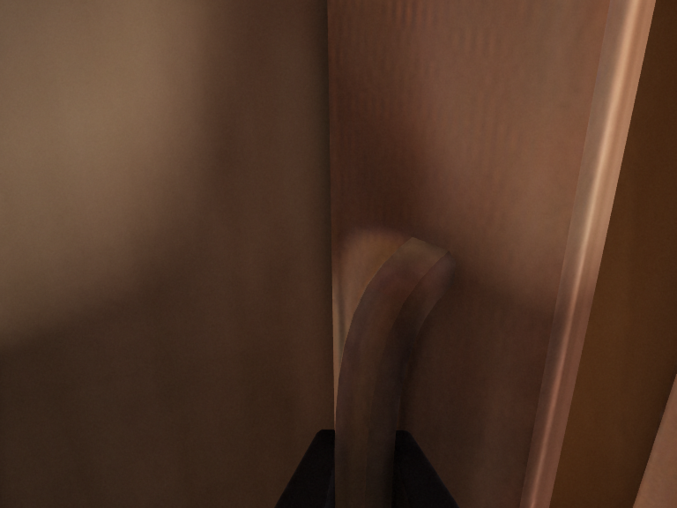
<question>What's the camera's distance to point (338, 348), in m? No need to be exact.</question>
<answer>0.13</answer>
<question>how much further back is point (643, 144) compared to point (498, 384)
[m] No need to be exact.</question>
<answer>0.08</answer>
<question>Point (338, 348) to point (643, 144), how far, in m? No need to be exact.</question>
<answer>0.12</answer>
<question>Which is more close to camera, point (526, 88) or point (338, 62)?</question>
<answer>point (526, 88)</answer>
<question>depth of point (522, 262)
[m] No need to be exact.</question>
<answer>0.08</answer>
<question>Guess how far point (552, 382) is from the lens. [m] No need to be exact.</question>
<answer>0.09</answer>
